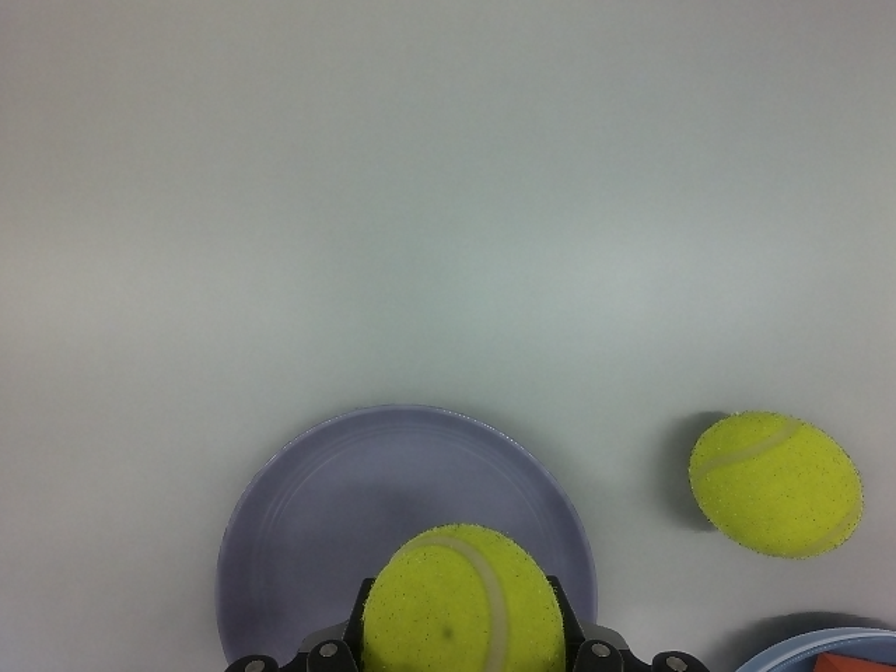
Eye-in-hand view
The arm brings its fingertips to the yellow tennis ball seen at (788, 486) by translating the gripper 14.0 cm to the right, 3.9 cm up and 1.0 cm forward.
